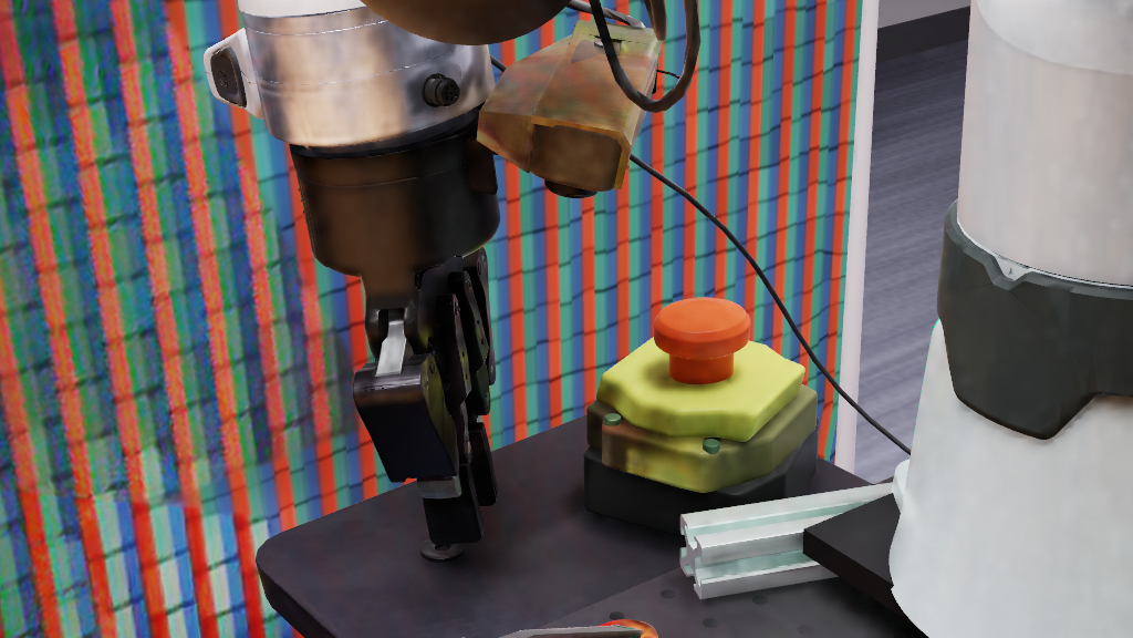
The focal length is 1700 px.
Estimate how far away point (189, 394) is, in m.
1.268
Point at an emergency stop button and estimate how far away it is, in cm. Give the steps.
Pixel: (692, 393)
Endpoints: (586, 418), (818, 418)
Size in pixels = 818 - 586 = 232 px
Actual size ≈ 10.3 cm
Depth = focal length × actual size / size in pixels = 1700 × 10.3 / 232 = 75.5 cm
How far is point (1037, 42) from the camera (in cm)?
50.4
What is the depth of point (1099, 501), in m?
0.542
